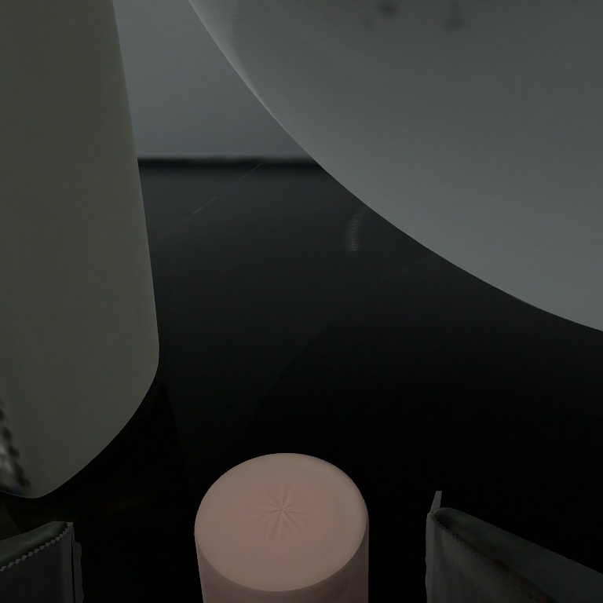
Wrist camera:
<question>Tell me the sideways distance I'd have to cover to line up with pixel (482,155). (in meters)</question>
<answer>Maybe 0.037 meters to the right.</answer>
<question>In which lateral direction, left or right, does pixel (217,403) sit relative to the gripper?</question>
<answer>Left, no doubt.</answer>
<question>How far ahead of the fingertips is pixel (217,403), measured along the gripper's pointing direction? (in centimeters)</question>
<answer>Looks like 5.6 centimeters.</answer>
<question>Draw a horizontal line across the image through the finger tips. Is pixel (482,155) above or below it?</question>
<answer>Pixel (482,155) appears above the finger tips in the image.</answer>
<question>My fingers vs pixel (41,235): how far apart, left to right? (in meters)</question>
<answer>Around 0.037 meters to the left.</answer>
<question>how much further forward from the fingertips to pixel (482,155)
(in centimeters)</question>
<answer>Something like 2.7 centimeters.</answer>
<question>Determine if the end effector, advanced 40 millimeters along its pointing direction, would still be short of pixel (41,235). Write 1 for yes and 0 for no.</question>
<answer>0</answer>
